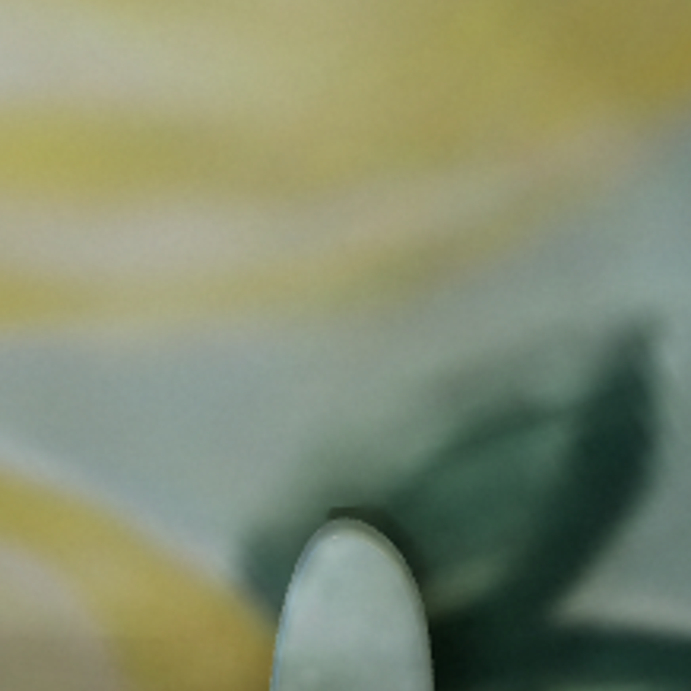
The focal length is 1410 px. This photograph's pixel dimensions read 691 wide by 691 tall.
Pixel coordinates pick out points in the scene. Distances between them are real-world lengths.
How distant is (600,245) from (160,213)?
0.081 feet

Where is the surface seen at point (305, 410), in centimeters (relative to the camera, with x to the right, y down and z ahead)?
(-0.2, 0.4, 8.7)

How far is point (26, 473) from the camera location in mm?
89

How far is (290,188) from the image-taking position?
0.08 m

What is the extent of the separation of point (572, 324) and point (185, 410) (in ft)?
0.08

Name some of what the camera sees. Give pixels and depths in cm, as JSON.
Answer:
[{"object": "white plastic utensil", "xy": [375, 651], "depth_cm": 9.7}]

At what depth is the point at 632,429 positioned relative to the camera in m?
0.09

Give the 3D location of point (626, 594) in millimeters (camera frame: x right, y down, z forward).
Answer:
(19, 17, 98)

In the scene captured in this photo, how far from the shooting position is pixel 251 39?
0.231 ft

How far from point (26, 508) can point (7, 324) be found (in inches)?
0.61

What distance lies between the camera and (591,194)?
0.08 m

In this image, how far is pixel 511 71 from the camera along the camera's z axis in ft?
0.24

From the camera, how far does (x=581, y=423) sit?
0.09 metres

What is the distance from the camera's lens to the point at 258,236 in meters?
0.08
